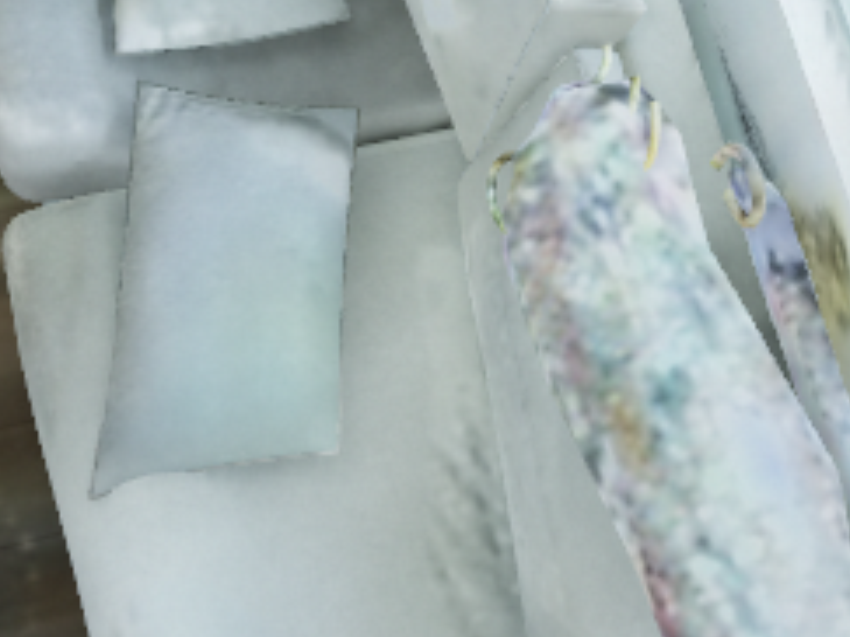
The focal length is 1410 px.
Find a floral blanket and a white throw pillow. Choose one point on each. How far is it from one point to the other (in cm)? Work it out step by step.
Floral blanket: pixel (662, 337), depth ≈ 157.6 cm
White throw pillow: pixel (250, 271), depth ≈ 188.4 cm
Offset across the image ≈ 50.0 cm
Depth offset = 188.4 - 157.6 = 30.8 cm
Total distance = sqrt(offset across the image^2 + depth offset^2) = sqrt(50.0^2 + 30.8^2) = 58.7 cm
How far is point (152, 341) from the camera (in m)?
1.845
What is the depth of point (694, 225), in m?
1.624
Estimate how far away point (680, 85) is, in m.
1.798
